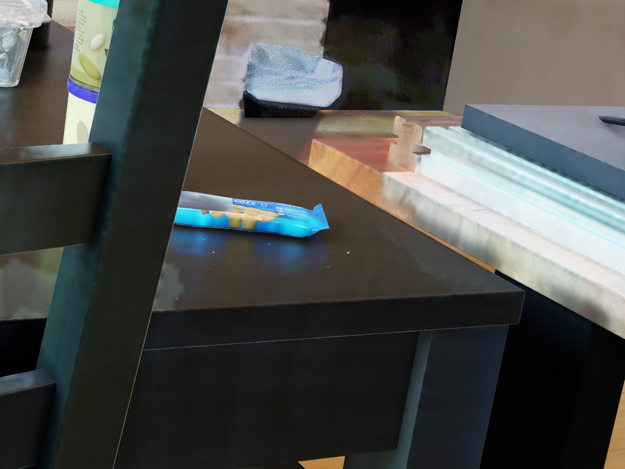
- How much farther off is pixel (546,166) than the granola bar at pixel (242,209), in cm?
- about 22.2 cm
- How much farther off is pixel (356,352) than pixel (65,379), in cm?
- about 16.2 cm
- How much farther off is pixel (55,58) than pixel (137,313), in cm?
- about 63.9 cm
- How much farther off is pixel (608,214) than pixel (154,362), in cm?
- about 26.1 cm
- What's the distance between pixel (608,214) and the granola bar at pixel (242,209), in cm?
- about 28.4 cm
- Report the point-to-point distance between pixel (65,379) and pixel (154,362). Measure in cm.
- about 9.6 cm
- Say how far pixel (356,352) is from pixel (137,313). Measure in cm.
- about 20.3 cm
